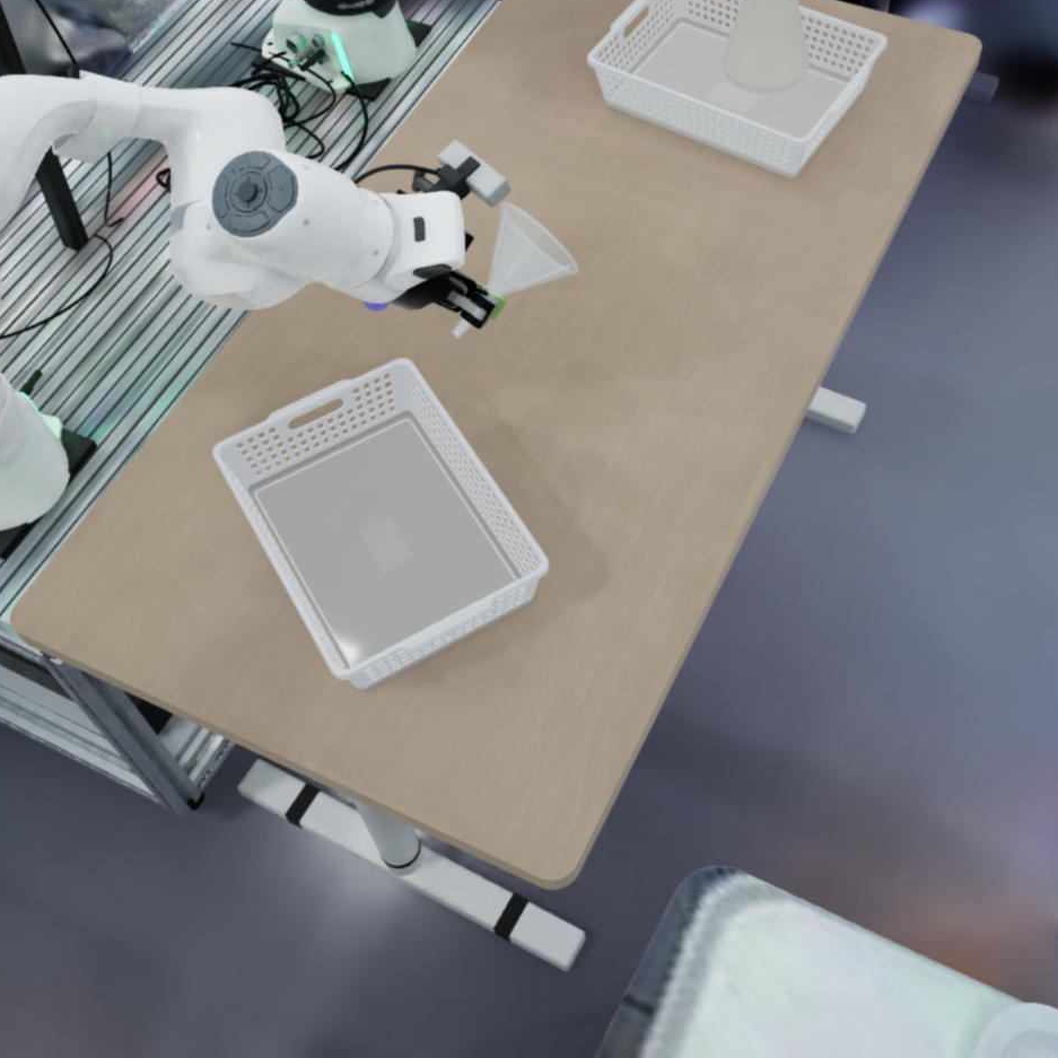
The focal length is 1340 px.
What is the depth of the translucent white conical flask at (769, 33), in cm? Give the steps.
Actual span: about 8.3 cm
Edges: (730, 33), (805, 33)
Apparent span = 805 - 730 = 75 px
Depth = focal length * actual span / apparent span = 1340 * 8.3 / 75 = 148.3 cm
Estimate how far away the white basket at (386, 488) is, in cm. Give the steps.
Actual span: about 21.8 cm
Edges: (278, 575), (482, 463)
Apparent span = sqrt((482 - 278)^2 + (575 - 463)^2) = 233 px
Depth = focal length * actual span / apparent span = 1340 * 21.8 / 233 = 125.4 cm
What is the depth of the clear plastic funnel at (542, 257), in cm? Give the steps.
Actual span: about 8.2 cm
Edges: (494, 247), (576, 264)
Apparent span = sqrt((576 - 494)^2 + (264 - 247)^2) = 84 px
Depth = focal length * actual span / apparent span = 1340 * 8.2 / 84 = 130.8 cm
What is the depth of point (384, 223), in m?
1.106
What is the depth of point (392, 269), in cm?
112.4
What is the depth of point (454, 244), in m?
1.118
